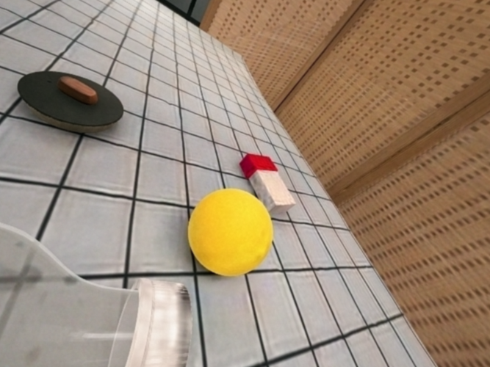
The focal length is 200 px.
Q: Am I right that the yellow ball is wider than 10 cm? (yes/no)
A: No.
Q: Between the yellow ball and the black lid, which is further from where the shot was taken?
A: The black lid.
